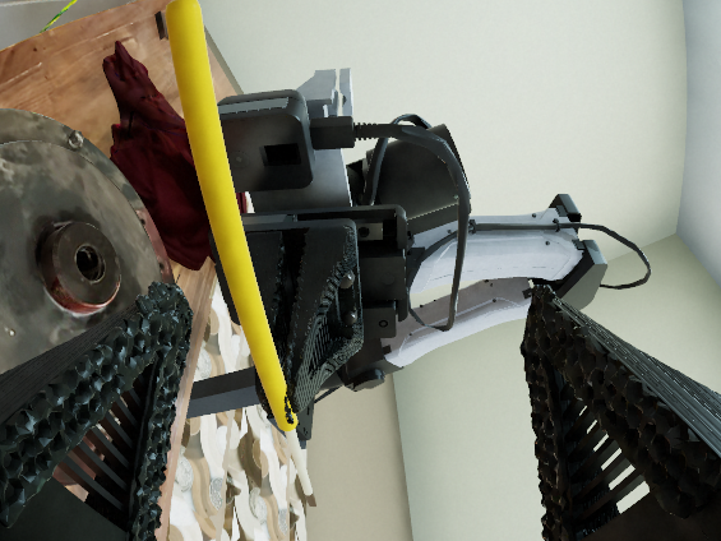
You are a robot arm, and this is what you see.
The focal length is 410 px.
(1) Which one is closer to the lens, the thin yellow rod at (186, 26) or point (370, 287), in this image?
Solution: The thin yellow rod at (186, 26).
(2) I want to know how far point (32, 69) is from the camera.
Solution: 0.246 m.
(3) Are the camera and point (623, 366) separated by more than 0.03 m?
Solution: Yes.
(4) Tell me which of point (13, 287) and point (8, 472) sits nearer to the lens.
Solution: Point (8, 472).
(5) Next: point (583, 375) or point (111, 250), which is closer to the camera?
Solution: Point (583, 375).
